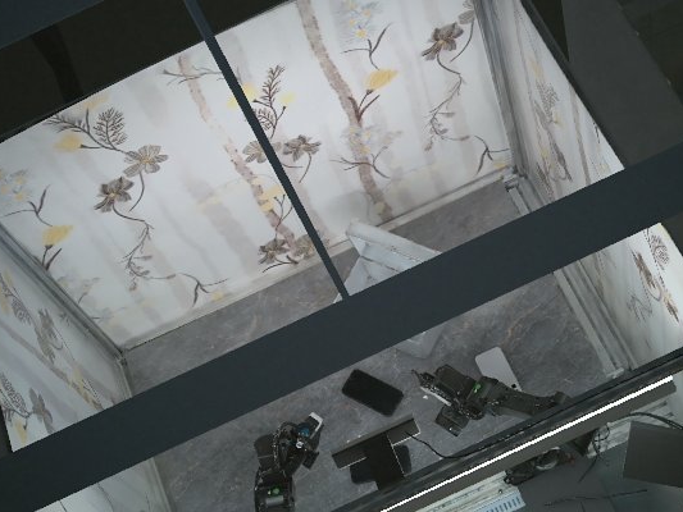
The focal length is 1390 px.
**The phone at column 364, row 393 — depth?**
~11.5 feet

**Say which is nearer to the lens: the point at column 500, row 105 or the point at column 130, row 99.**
the point at column 130, row 99

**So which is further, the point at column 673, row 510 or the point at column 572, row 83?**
the point at column 673, row 510

